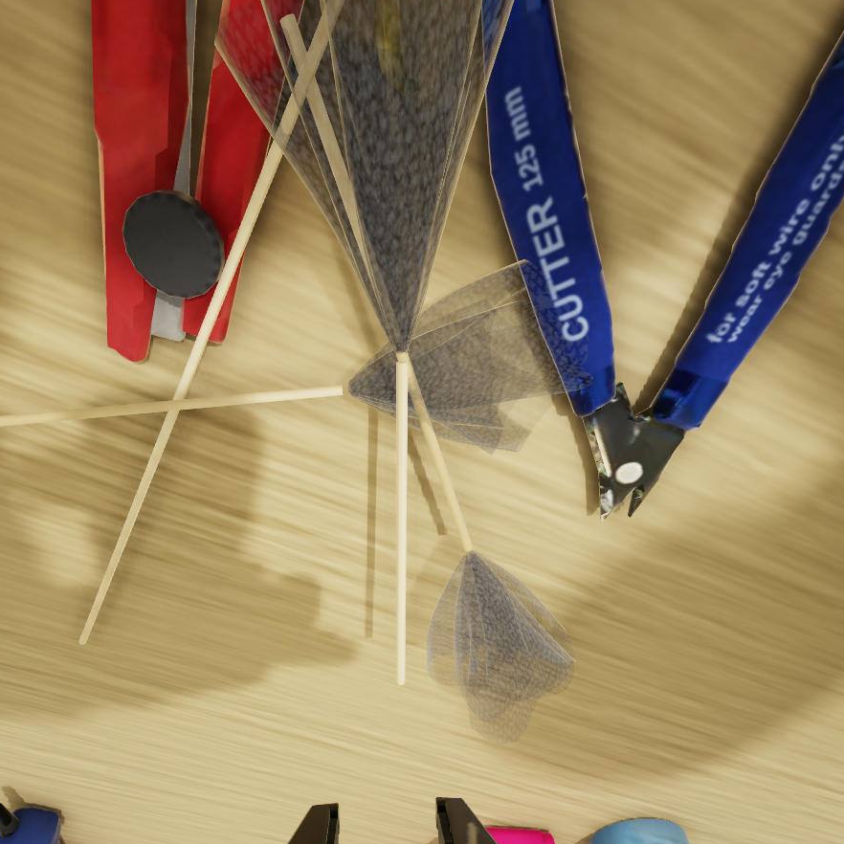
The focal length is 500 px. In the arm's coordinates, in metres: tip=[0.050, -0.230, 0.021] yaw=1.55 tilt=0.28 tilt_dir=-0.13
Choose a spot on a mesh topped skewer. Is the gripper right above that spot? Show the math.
Mesh topped skewer: at (311, 66)
Spot straight below the gripper: (391, 503)
Offset right in the picture ~ -0.015 m
Offset up in the picture ~ 0.113 m
Picture right, in the arm's axes = (cos(yaw), sin(yaw)) = (cos(1.55), sin(1.55)) = (0.021, 1.000)
Picture up, in the arm's axes = (-sin(yaw), cos(yaw)) = (-1.000, 0.021)
Move = offset right * picture right + offset up * picture up = -0.015 * (0.021, 1.000) + 0.113 * (-1.000, 0.021) = (-0.113, -0.013) m
Goal = tip + move = (0.050, -0.230) + (-0.113, -0.013) = (-0.063, -0.243) m
Length of the move = sqrt((-0.113)**2 + (-0.013)**2) = 0.114 m
Lined up (within 0.02 m)? 0.114 >= 0.02, so no
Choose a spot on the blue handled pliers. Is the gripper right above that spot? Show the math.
Blue handled pliers: at (835, 144)
Spot straight below the gripper: (391, 503)
Offset right in the picture ~ 0.090 m
Offset up in the picture ~ 0.103 m
Picture right, in the arm's axes = (cos(yaw), sin(yaw)) = (cos(1.55), sin(1.55)) = (0.021, 1.000)
Picture up, in the arm's axes = (-sin(yaw), cos(yaw)) = (-1.000, 0.021)
Move = offset right * picture right + offset up * picture up = 0.090 * (0.021, 1.000) + 0.103 * (-1.000, 0.021) = (-0.101, 0.092) m
Goal = tip + move = (0.050, -0.230) + (-0.101, 0.092) = (-0.051, -0.138) m
Length of the move = sqrt((-0.101)**2 + 0.092**2) = 0.137 m
Lined up (within 0.02 m)? 0.137 >= 0.02, so no
